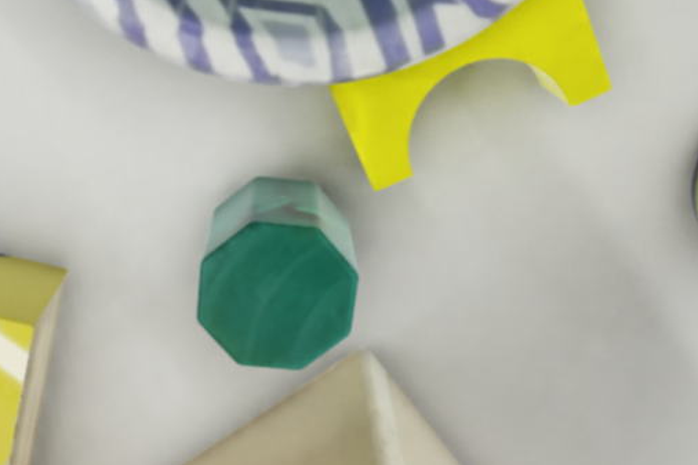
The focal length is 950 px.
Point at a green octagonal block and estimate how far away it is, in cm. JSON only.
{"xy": [280, 251], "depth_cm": 22.4}
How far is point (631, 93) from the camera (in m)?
0.252
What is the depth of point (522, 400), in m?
0.286
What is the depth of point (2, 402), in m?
0.238
